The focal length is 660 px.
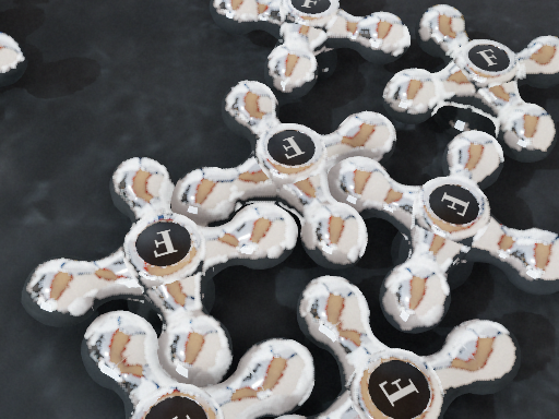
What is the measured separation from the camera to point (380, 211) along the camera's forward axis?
174mm

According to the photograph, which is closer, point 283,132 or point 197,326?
point 197,326

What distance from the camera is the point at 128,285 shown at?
15.3 cm

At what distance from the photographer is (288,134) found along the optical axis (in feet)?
0.584

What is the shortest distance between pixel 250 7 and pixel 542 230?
0.115 meters

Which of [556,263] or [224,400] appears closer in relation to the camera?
[224,400]

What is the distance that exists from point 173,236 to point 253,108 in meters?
0.049

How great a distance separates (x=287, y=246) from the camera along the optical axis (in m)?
0.163

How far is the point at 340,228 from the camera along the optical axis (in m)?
0.161

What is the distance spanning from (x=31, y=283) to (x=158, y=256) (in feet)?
0.095

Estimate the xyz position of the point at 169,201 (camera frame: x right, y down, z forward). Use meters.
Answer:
(-0.029, -0.002, 0.173)

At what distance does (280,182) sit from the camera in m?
0.172

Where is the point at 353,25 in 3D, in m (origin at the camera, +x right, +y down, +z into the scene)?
(0.024, -0.059, 0.214)

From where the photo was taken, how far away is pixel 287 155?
17.3 cm

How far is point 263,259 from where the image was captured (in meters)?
0.161

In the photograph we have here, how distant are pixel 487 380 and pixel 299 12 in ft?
0.411

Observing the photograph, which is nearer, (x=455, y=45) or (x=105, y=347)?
(x=105, y=347)
